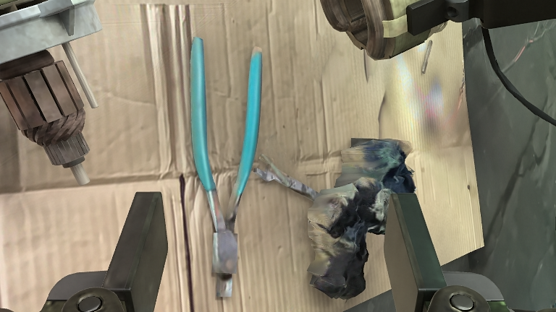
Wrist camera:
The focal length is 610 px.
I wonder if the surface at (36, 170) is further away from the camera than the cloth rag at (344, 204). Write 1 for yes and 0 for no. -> 0
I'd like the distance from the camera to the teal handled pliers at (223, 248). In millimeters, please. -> approx. 561 millimeters
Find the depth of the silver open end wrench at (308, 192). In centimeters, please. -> approx. 67.6 centimeters
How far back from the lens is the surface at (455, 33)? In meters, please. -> approx. 1.049 meters
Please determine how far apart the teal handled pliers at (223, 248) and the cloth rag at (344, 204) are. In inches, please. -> approx. 6.4 inches
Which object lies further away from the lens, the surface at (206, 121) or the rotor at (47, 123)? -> the surface at (206, 121)
